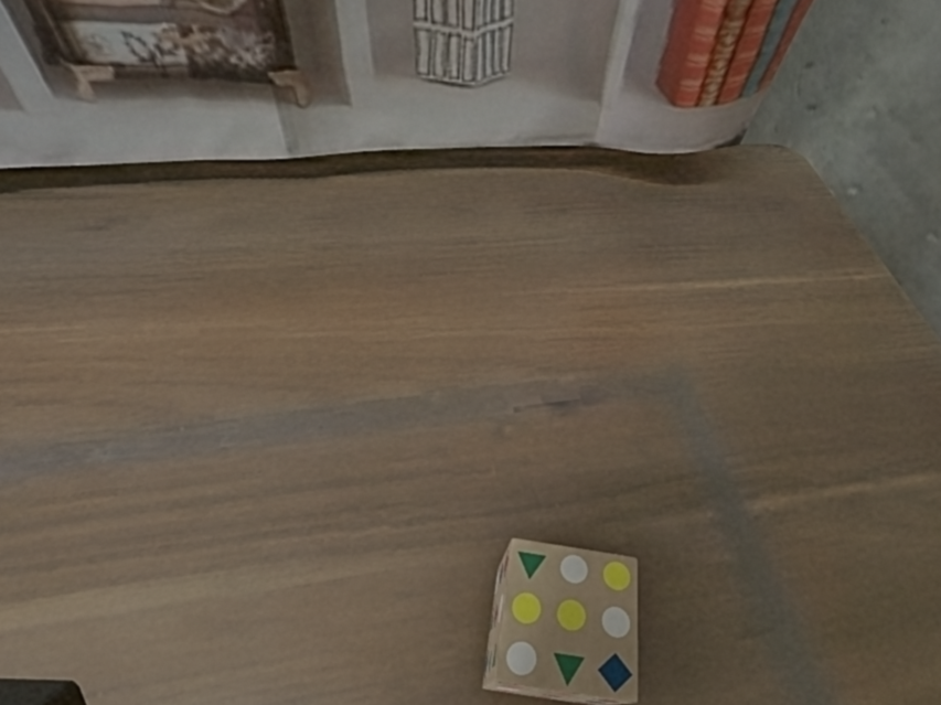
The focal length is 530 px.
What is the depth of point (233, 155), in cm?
37.3
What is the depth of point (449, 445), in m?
0.311
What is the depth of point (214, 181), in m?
0.397
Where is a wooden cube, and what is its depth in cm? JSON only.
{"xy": [543, 623], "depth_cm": 21.4}
